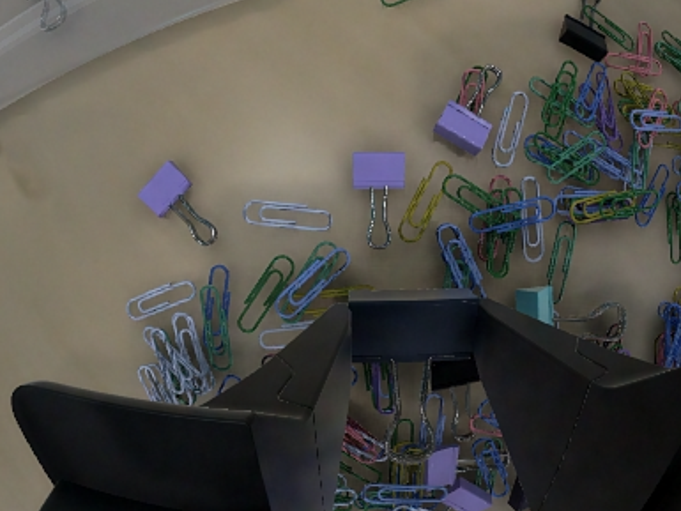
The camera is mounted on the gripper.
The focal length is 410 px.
Is the distance from the camera to the purple binder clip located at (x=437, y=476) smaller than the distance from the camera to the dark blue binder clip located at (x=428, y=329)?
a. Yes b. No
=> b. No
How far does the point at (x=4, y=161) lie from the point of view of this shot?
a. 20 cm b. 13 cm c. 9 cm
=> b. 13 cm
What distance is there between the dark blue binder clip located at (x=428, y=329) and the point at (x=225, y=299)?
a. 7 cm b. 13 cm
=> a. 7 cm
Tell me the distance between the camera and the point at (x=545, y=105).
a. 18 cm b. 8 cm c. 12 cm
=> c. 12 cm
What depth would a depth sensor at the camera report for the point at (x=225, y=299)?
a. 35 cm b. 21 cm c. 13 cm
=> c. 13 cm
Camera-to-point at (x=535, y=73) range?
a. 13 cm b. 29 cm c. 19 cm
=> a. 13 cm
Camera distance of the point at (x=427, y=131)?
a. 8 cm b. 13 cm c. 5 cm d. 20 cm
=> b. 13 cm
